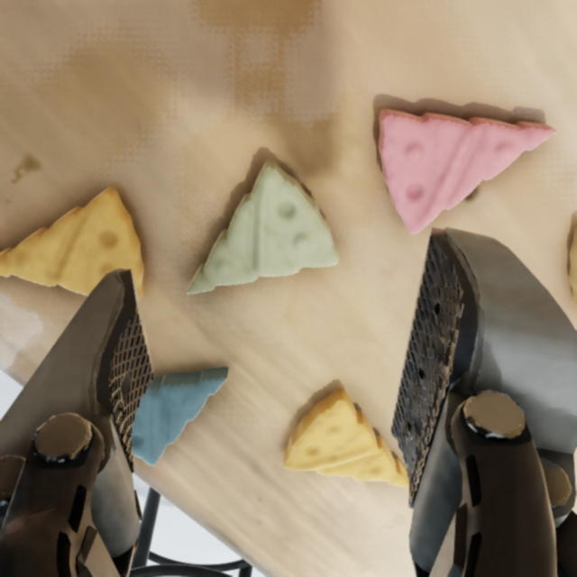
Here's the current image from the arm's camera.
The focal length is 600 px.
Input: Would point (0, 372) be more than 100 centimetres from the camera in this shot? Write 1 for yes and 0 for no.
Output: 0
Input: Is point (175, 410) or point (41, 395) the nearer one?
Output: point (41, 395)
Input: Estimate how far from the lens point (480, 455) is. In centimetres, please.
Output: 7.6
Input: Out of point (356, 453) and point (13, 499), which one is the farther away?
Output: point (356, 453)
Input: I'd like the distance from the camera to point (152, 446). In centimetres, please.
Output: 21.9
